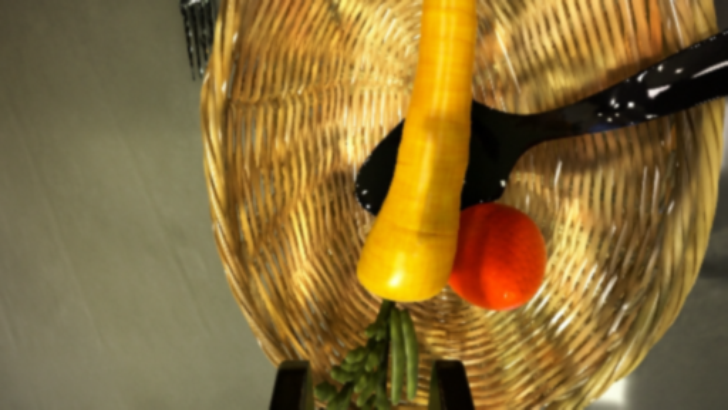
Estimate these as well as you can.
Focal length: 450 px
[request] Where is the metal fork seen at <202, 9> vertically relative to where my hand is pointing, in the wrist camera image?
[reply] 6.8 centimetres up.
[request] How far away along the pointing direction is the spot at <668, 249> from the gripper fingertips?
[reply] Around 5.6 centimetres.
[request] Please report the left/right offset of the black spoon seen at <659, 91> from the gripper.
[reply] 8.7 centimetres right.
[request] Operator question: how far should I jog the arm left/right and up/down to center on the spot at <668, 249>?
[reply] 10.5 centimetres right; 0.2 centimetres up.
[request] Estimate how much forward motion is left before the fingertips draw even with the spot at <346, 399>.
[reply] Around 4.5 centimetres.
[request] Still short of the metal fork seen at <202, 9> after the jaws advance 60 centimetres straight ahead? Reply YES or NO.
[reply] NO.
